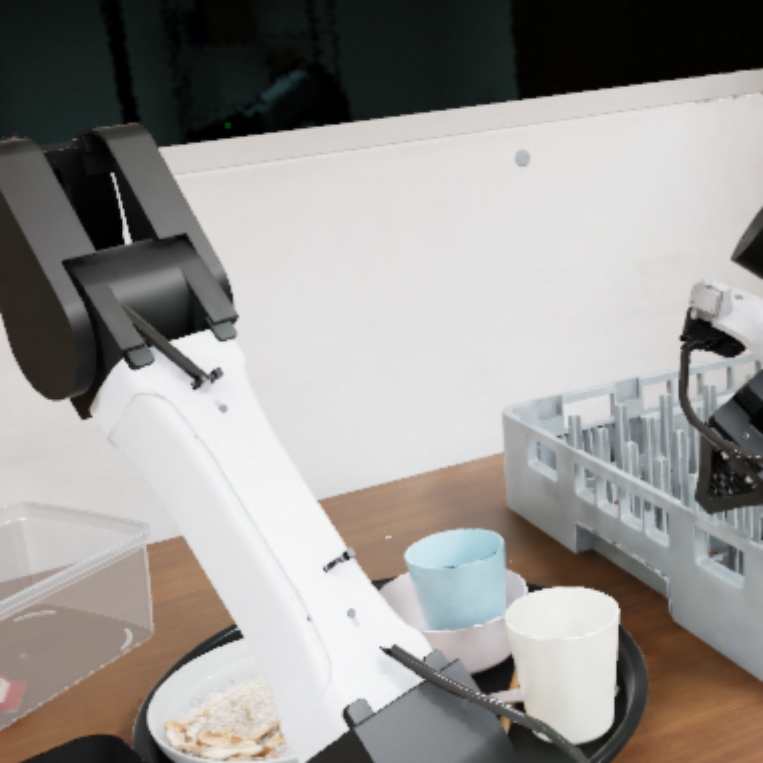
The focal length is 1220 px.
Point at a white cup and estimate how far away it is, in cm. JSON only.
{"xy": [581, 623], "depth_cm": 83.8}
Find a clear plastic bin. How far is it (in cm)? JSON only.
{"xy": [15, 581], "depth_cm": 110.2}
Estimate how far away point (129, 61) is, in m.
1.188
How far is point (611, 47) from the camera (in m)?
1.417
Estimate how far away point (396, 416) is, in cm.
133.6
